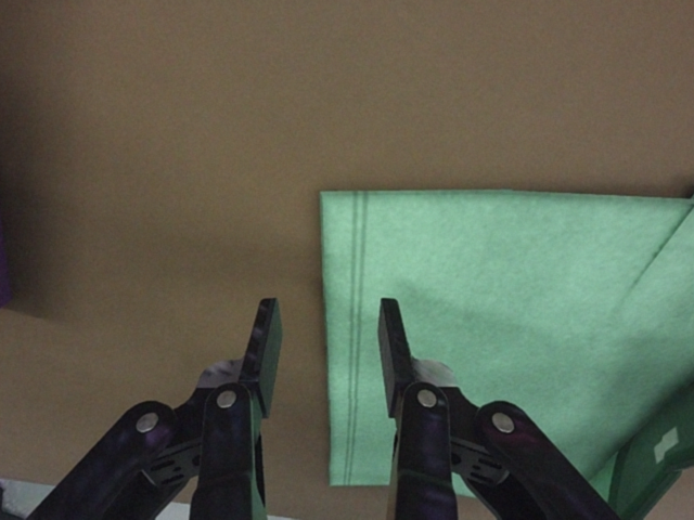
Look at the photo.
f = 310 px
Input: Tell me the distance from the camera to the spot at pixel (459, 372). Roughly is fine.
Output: As far as I can tell, the spot at pixel (459, 372) is 20 centimetres from the camera.
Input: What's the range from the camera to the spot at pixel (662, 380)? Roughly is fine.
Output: In this image, the depth of the spot at pixel (662, 380) is roughly 19 centimetres.
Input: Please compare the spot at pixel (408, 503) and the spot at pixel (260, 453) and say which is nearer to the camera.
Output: Of the spot at pixel (408, 503) and the spot at pixel (260, 453), nearest the camera position is the spot at pixel (408, 503).
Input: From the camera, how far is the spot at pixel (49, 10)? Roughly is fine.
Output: As far as I can tell, the spot at pixel (49, 10) is 9 centimetres from the camera.
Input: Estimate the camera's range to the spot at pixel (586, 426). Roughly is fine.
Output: From where the picture was taken, the spot at pixel (586, 426) is about 22 centimetres away.
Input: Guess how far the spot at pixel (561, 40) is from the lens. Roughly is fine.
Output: The picture puts the spot at pixel (561, 40) at a depth of 10 centimetres.
